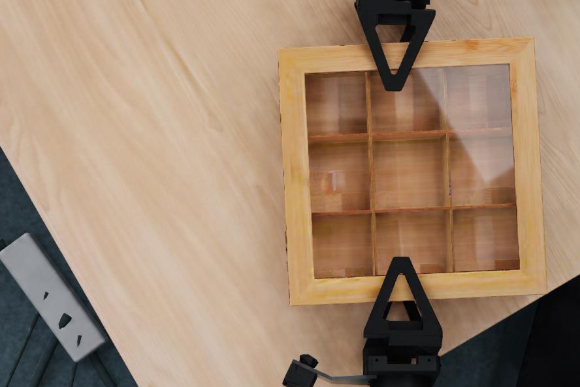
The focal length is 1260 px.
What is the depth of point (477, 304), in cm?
121.8
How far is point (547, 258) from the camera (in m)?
1.220
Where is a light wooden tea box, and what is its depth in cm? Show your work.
Pixel: (368, 186)
Edge pixels: (283, 177), (540, 165)
Apparent span = √((540 − 283)² + (177 − 165)²) = 257 px
True span ≈ 22.8 cm
Depth = focal length × true span / apparent span = 1260 × 22.8 / 257 = 111.8 cm
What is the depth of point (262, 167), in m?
1.225
